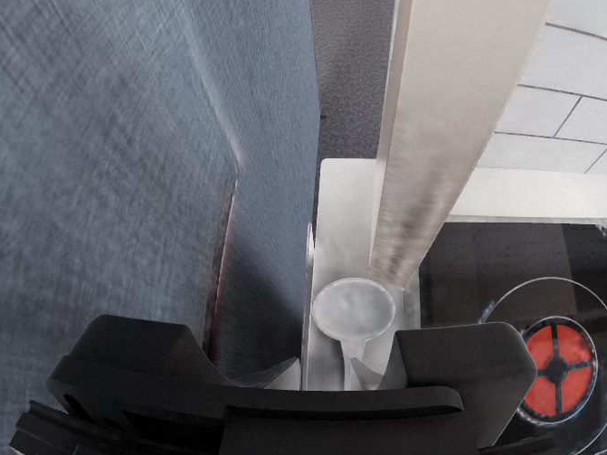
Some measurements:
pixel (200, 236) z-depth: 22.8 cm
pixel (505, 149) depth value: 18.0 cm
the grey ladle near (358, 314) z-depth: 17.2 cm
depth of pixel (391, 306): 15.9 cm
pixel (230, 3) z distance from camera: 23.6 cm
